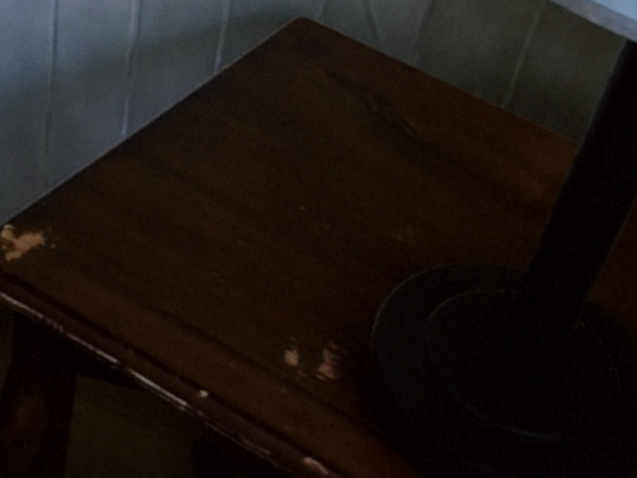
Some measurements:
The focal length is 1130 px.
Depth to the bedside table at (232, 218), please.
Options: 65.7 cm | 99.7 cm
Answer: 65.7 cm
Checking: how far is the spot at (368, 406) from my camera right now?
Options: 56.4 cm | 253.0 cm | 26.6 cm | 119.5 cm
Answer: 56.4 cm
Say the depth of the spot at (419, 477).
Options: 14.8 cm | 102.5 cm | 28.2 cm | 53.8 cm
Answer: 53.8 cm
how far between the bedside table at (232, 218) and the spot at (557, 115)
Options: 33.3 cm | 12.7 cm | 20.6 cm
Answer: 33.3 cm
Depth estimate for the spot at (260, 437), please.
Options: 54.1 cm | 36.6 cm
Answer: 54.1 cm
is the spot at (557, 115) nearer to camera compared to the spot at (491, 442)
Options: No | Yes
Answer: No
